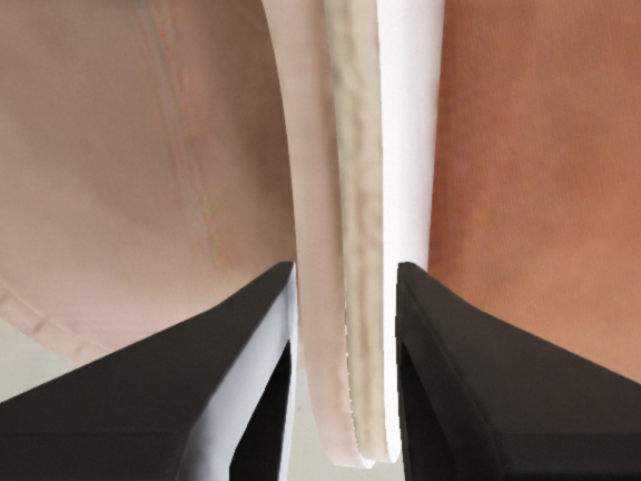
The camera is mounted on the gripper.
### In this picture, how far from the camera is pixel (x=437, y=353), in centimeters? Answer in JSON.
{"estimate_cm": 8.6}

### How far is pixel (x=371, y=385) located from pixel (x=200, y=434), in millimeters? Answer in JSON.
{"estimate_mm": 126}

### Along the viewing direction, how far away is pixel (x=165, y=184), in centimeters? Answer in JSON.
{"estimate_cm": 30.9}

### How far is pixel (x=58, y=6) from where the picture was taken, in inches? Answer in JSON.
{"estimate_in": 10.7}

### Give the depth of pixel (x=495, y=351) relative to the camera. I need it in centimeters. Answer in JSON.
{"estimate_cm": 8.1}

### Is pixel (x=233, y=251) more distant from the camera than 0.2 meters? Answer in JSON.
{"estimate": true}

